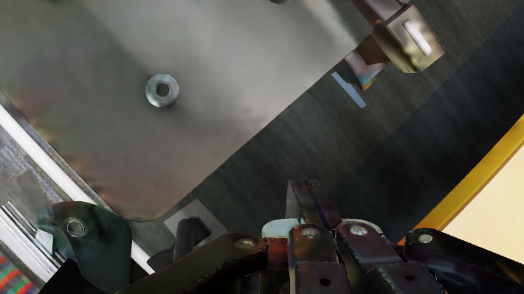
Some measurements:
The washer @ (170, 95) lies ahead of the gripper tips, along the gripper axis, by 105 millimetres.
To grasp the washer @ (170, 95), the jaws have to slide left.
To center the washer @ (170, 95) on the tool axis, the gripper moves 53 millimetres to the left and 19 millimetres up.
